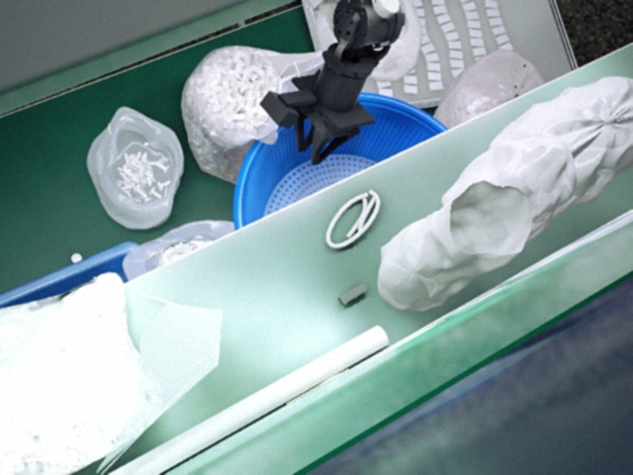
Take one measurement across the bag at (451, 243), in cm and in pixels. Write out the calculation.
Actual size ≈ 8.3 cm
Edge pixels: (432, 214), (474, 278)
Apparent size = √((474 - 432)² + (278 - 214)²) = 77 px
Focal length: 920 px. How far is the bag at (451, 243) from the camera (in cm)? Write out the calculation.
Distance from the camera = focal length · actual size / apparent size = 920 · 8.3 / 77 = 99.2 cm
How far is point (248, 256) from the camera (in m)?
1.071
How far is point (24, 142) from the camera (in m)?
1.440
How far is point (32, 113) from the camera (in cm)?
145.7
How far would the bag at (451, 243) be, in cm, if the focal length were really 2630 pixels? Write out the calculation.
Distance from the camera = focal length · actual size / apparent size = 2630 · 8.3 / 77 = 283.5 cm
